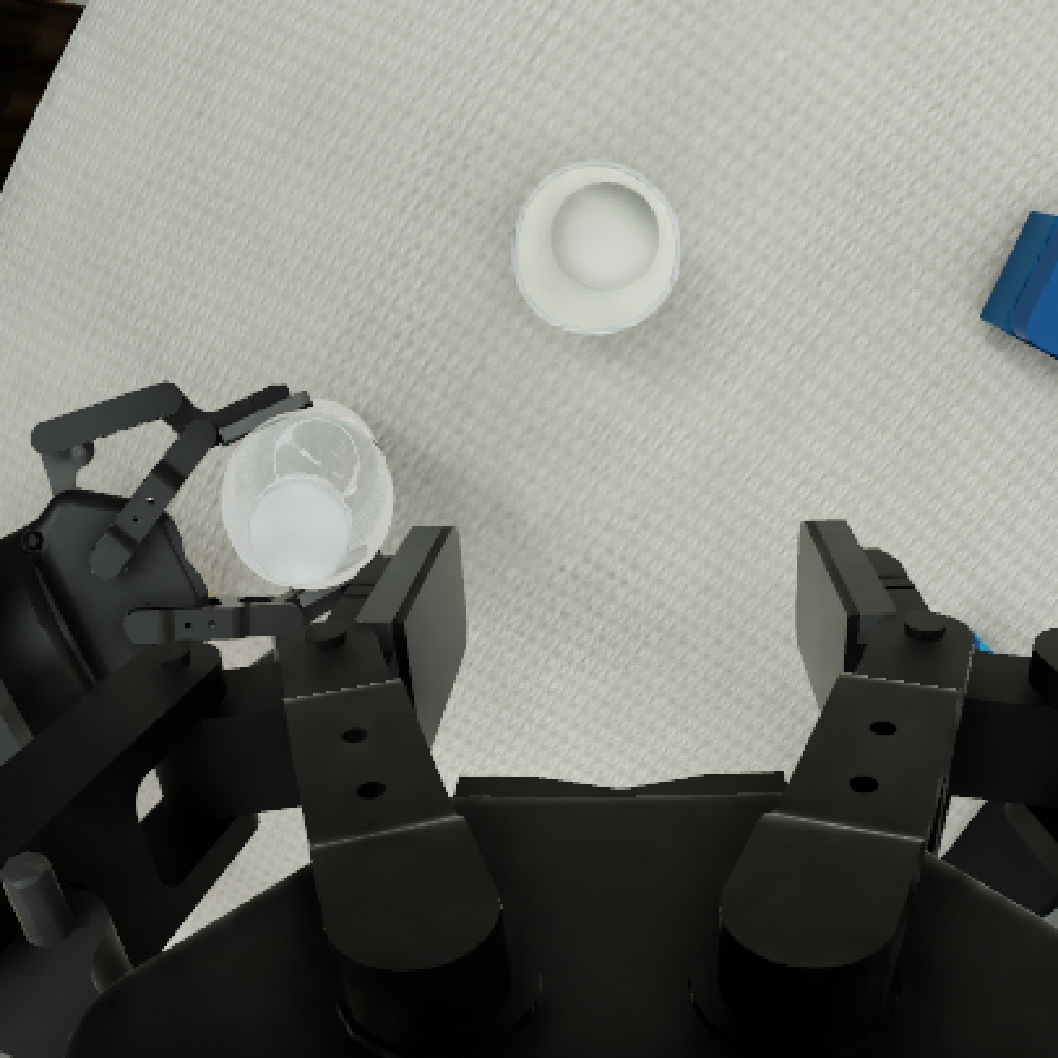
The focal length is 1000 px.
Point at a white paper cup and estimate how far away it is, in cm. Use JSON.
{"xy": [592, 228], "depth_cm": 46.8}
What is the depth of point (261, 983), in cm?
6.2
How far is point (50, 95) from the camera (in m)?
0.44
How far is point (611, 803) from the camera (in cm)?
8.6
